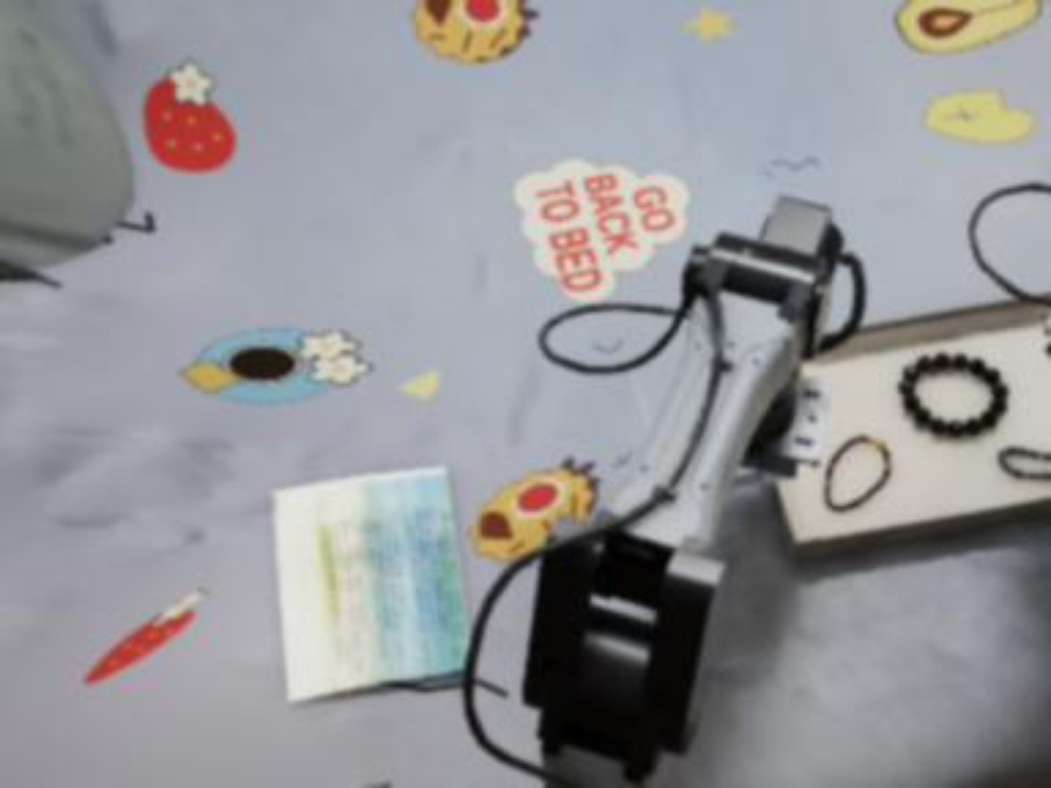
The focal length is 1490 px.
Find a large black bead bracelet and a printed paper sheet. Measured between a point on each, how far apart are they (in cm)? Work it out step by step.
Large black bead bracelet: at (981, 422), depth ≈ 122.9 cm
Printed paper sheet: at (370, 562), depth ≈ 116.4 cm
Offset across the image ≈ 50.1 cm
Depth offset = 122.9 - 116.4 = 6.5 cm
Total distance = sqrt(offset across the image^2 + depth offset^2) = sqrt(50.1^2 + 6.5^2) = 50.5 cm
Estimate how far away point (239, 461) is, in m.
1.22
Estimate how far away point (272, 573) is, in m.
1.16
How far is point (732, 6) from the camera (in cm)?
155.2
